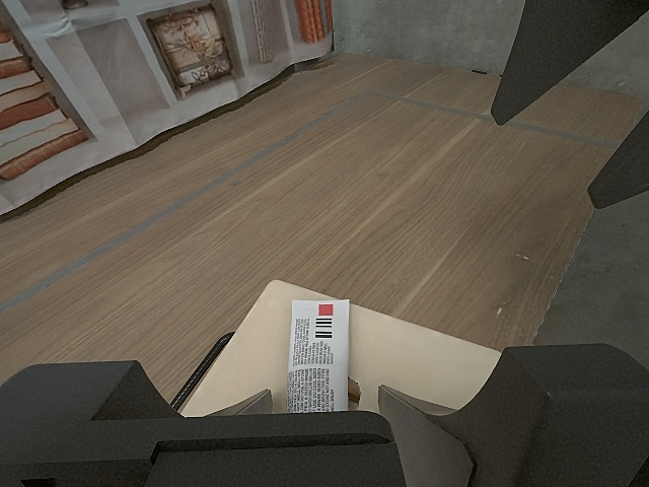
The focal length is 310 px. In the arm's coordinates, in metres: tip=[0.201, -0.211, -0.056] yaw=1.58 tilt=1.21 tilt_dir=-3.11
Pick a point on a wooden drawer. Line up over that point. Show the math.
Wooden drawer: at (209, 357)
Where the gripper would land: (326, 399)
Offset right in the picture: about -0.097 m
Offset up in the picture: about 0.058 m
Picture right, in the arm's axes = (cos(yaw), sin(yaw)) = (cos(1.58), sin(1.58)) = (-0.009, 1.000)
Picture up, in the arm's axes = (-sin(yaw), cos(yaw)) = (-1.000, -0.009)
Move = offset right * picture right + offset up * picture up = -0.097 * (-0.009, 1.000) + 0.058 * (-1.000, -0.009) = (-0.057, -0.098) m
Target = tip + move = (0.201, -0.211) + (-0.057, -0.098) = (0.144, -0.309) m
Length of the move = sqrt((-0.057)^2 + (-0.098)^2) = 0.113 m
Lined up already (within 0.02 m)? 0.113 >= 0.02, so no
